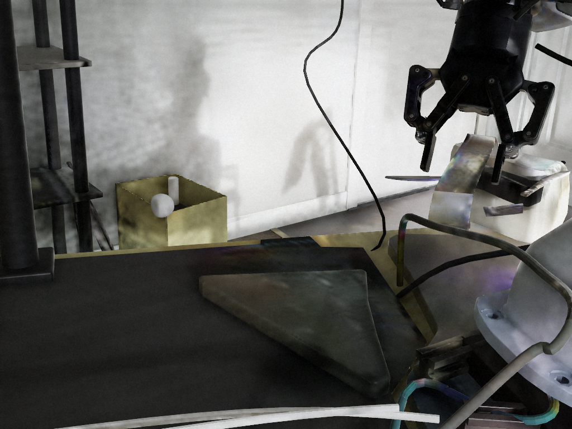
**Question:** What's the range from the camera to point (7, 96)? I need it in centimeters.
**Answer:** 58.1 cm.

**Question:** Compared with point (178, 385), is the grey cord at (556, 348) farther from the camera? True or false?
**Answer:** False.

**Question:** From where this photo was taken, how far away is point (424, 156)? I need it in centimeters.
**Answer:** 68.8 cm.

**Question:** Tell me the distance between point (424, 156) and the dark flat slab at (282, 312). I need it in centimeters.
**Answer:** 23.2 cm.

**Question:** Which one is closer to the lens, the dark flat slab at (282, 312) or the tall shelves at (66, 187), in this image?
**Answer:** The dark flat slab.

